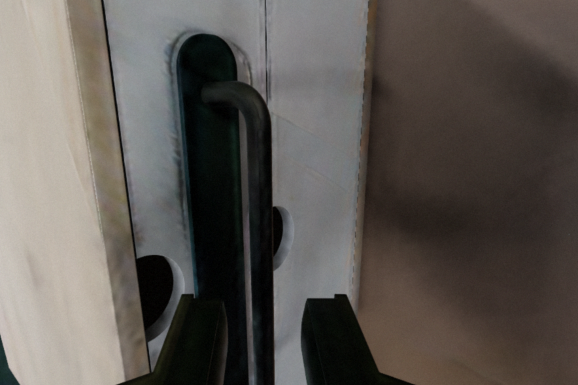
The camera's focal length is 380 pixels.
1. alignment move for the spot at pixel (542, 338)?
Roughly 17.4 cm right and 6.4 cm down.
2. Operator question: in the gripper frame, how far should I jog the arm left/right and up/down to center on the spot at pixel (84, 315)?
Move the gripper 8.2 cm left and 1.6 cm down.
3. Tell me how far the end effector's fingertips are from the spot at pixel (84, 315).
Something like 8.7 cm.
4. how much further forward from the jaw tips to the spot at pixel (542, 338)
Still 7.4 cm.
